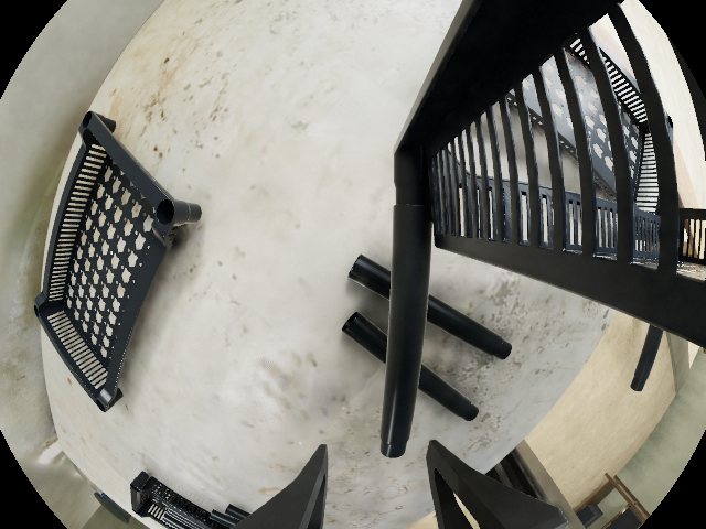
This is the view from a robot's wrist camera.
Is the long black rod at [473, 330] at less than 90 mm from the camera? nope
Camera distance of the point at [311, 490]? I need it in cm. 6.6 cm
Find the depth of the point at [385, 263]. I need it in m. 0.182 m
